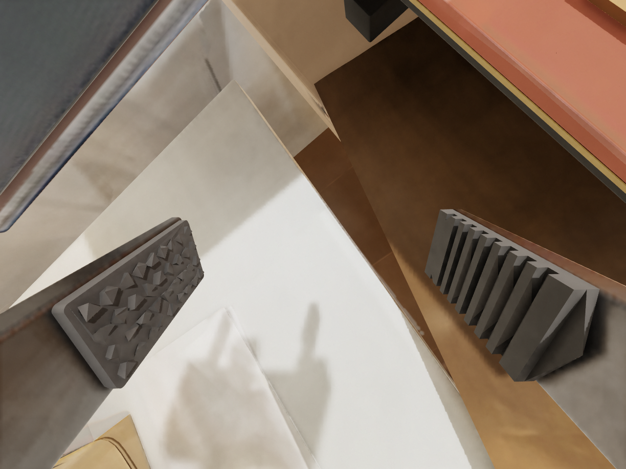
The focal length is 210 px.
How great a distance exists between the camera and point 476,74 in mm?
175

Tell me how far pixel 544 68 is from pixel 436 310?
0.526 feet

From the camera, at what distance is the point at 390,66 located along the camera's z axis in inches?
7.59

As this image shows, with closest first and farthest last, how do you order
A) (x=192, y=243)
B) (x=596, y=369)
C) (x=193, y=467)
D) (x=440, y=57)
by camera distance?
(x=596, y=369) → (x=192, y=243) → (x=440, y=57) → (x=193, y=467)

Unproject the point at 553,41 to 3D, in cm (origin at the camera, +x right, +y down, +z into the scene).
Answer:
(8.9, -7.1, 7.9)

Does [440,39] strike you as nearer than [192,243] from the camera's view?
No

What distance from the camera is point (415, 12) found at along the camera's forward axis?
4.28 inches

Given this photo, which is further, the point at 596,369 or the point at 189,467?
the point at 189,467

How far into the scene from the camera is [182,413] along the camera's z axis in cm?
26.5

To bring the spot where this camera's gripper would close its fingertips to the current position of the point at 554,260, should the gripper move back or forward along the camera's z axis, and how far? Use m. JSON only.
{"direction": "back", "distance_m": 0.032}

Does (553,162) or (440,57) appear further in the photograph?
(440,57)

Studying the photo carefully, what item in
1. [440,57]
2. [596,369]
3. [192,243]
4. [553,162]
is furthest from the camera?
[440,57]

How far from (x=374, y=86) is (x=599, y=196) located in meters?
0.190

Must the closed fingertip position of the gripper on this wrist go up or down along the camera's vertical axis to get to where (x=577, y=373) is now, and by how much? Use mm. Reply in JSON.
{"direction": "down", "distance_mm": 20}

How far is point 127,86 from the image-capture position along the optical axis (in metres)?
0.088

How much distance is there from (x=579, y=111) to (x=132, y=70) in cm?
16.9

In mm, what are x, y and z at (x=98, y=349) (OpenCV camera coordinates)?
(-39, 21, 39)

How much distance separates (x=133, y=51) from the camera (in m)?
0.081

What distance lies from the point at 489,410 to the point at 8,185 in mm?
319

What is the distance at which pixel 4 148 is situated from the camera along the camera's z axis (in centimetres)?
7.9

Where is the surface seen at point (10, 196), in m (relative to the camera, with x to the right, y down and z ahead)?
(-0.138, -0.017, 0.097)

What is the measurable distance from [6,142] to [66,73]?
36mm

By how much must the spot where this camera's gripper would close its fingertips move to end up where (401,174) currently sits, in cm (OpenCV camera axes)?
(7.7, -5.7, 11.5)

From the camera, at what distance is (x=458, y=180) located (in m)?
0.176

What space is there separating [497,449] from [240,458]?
0.838 feet

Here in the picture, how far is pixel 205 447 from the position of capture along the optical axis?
0.256m

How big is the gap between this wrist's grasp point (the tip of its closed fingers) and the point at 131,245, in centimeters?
5.0
